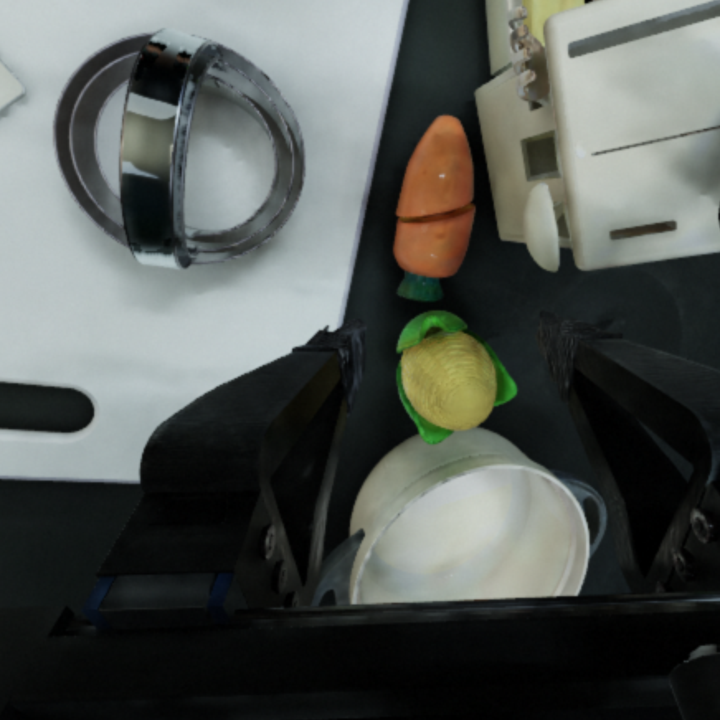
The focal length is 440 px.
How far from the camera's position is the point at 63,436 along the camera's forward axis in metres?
0.22

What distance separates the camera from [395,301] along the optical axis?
0.22 m

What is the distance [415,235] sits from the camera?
0.18m

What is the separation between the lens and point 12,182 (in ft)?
0.59

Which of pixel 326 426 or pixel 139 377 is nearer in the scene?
pixel 326 426

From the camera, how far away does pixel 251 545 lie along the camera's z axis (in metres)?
0.08

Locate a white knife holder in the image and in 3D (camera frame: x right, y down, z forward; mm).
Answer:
[626, 205], at (75, -43, 107)

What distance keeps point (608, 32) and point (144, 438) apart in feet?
0.76

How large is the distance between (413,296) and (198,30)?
0.451ft

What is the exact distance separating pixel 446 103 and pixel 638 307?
0.547 feet

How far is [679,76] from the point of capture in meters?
0.09

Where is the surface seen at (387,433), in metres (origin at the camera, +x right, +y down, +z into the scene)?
(0.018, 0.037, 0.246)

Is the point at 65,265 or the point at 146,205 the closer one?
the point at 146,205

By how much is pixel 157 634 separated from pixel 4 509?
0.21 meters

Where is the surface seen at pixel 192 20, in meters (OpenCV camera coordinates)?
(-0.064, -0.135, 0.167)

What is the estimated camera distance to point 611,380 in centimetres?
9.5

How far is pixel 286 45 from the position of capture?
17.2 centimetres

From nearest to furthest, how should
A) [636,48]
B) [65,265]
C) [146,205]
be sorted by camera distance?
[636,48] < [146,205] < [65,265]
